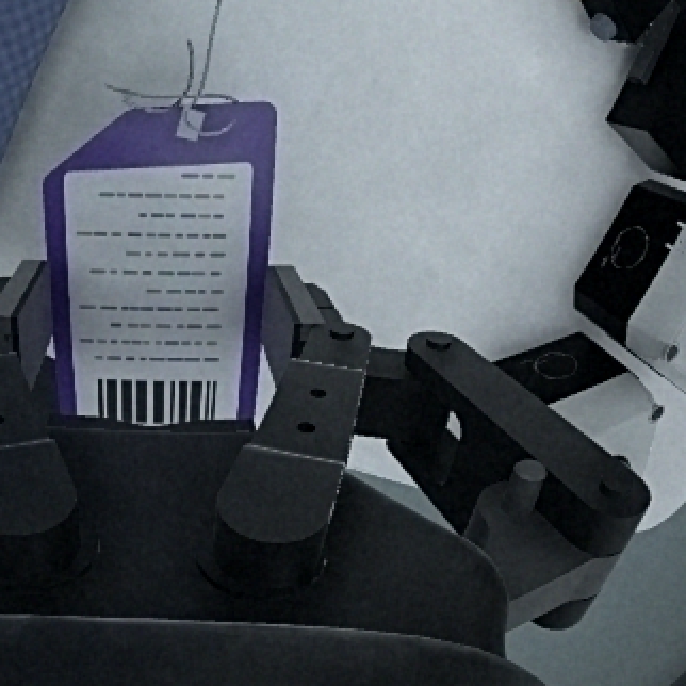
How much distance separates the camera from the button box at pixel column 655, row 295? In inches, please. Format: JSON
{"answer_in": 9.1}

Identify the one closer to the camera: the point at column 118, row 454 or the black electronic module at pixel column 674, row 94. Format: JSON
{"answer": "point at column 118, row 454"}

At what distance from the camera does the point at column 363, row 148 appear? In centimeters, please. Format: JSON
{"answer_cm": 21.3}

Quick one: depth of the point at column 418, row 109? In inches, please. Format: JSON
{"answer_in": 8.4}

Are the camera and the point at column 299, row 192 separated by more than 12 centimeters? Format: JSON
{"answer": true}

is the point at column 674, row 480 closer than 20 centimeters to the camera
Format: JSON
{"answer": false}

